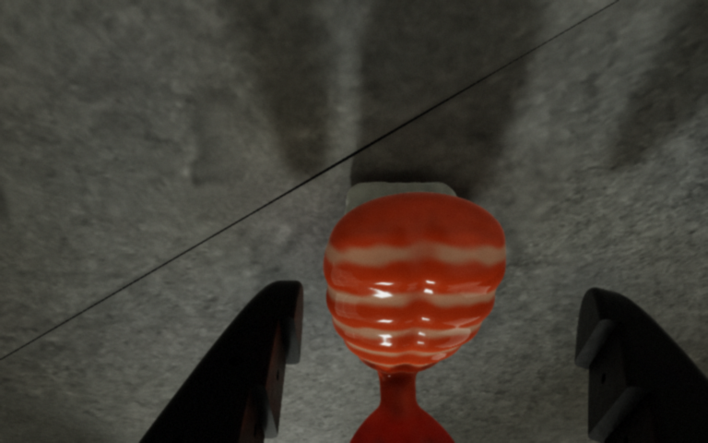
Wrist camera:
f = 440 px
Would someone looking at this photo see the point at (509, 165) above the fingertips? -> Yes.
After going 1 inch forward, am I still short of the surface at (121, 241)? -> No.
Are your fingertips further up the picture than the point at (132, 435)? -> Yes.
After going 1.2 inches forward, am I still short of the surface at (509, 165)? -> No.
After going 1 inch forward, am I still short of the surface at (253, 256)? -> No.
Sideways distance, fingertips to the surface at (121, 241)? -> Left by 1.9 inches.
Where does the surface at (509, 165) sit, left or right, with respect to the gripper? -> Right.
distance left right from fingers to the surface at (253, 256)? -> Left by 1.0 inches.
